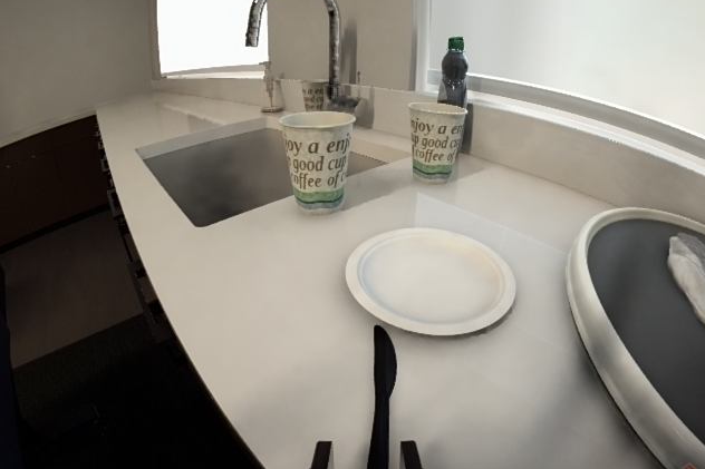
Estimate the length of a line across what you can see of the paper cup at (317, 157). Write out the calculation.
Real size ≈ 13.4 cm
Endpoints: (317, 111), (317, 216)
Apparent size = 216 - 111 = 105 px
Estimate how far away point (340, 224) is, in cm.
38.6
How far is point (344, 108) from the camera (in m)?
0.756
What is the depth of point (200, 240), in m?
0.351
